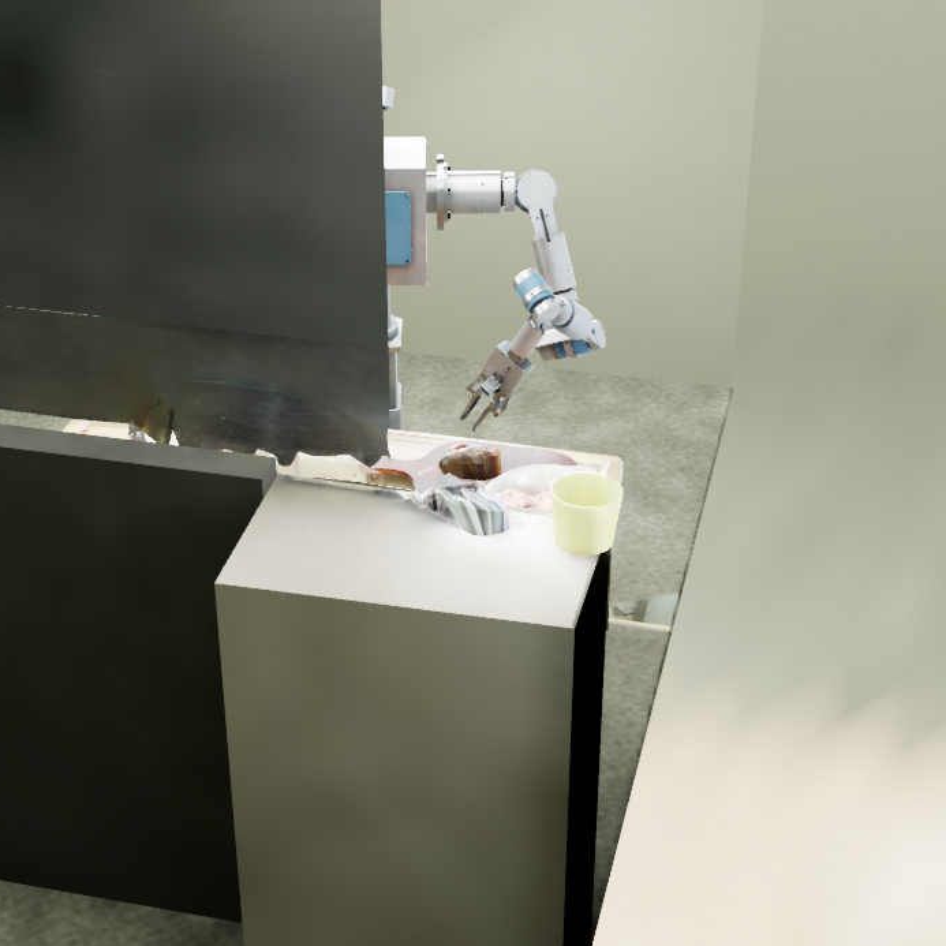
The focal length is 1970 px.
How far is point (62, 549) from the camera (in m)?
3.95
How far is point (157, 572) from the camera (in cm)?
392.3
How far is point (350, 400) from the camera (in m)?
3.77
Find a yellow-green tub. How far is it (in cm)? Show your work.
Location: (584, 501)
Edges: (586, 472), (586, 555)
Apparent span = 555 − 472 = 83 px
Real span ≈ 16.1 cm
Depth = focal length × real span ÷ apparent span = 1970 × 16.1 ÷ 83 = 382.1 cm
